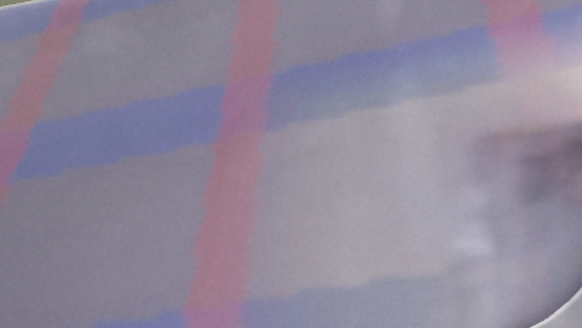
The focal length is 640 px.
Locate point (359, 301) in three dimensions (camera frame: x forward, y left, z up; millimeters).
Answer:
(386, -43, -85)

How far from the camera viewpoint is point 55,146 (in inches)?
23.91

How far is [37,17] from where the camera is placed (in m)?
0.793

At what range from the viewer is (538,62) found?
47.6cm

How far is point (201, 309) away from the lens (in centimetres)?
42.4

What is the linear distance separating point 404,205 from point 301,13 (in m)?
0.269

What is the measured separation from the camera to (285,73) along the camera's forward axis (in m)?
0.570

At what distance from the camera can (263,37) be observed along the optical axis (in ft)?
2.028

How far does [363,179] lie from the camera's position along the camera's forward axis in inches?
17.91

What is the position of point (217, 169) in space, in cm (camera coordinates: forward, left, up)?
(51.4, 5.5, -0.6)

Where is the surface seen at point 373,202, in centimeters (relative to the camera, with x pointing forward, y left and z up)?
(43.7, -5.8, -2.7)

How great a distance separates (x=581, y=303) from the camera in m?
0.310

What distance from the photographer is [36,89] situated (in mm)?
684
